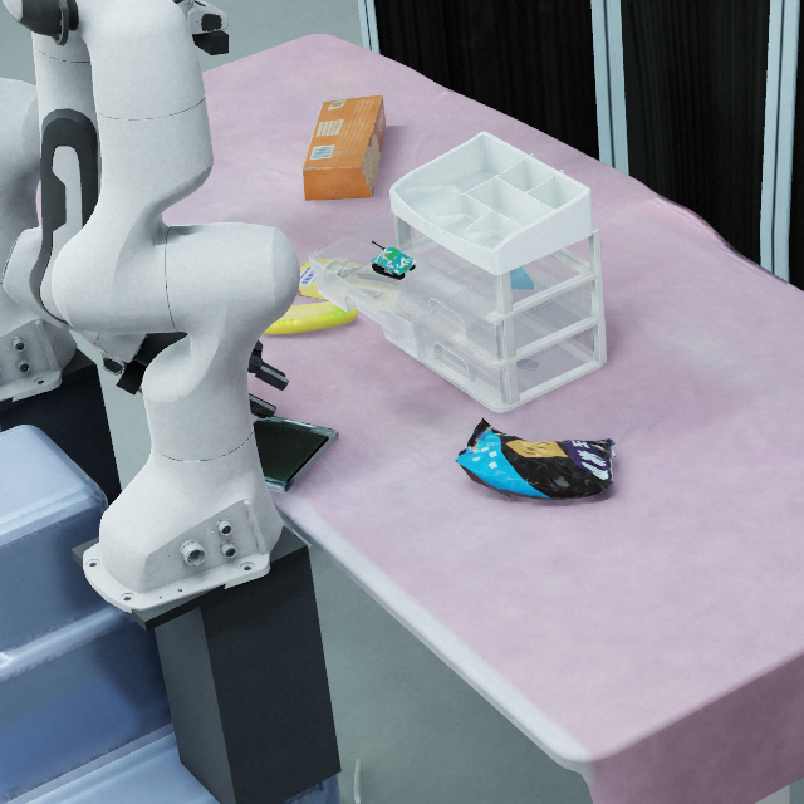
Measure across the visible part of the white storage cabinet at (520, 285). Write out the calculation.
Actual size ≈ 31.1 cm
Endpoints: (390, 197), (606, 343)
Size in the image = √((606 − 390)² + (343 − 197)²) = 261 px
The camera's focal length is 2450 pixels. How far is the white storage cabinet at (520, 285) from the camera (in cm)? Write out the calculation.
Depth = focal length × actual size / size in the image = 2450 × 31.1 / 261 = 291.9 cm
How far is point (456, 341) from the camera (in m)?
2.900
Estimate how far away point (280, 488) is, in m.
2.786
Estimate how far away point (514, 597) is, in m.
2.593
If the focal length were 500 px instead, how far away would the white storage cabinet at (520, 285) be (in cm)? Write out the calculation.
Depth = focal length × actual size / size in the image = 500 × 31.1 / 261 = 59.6 cm
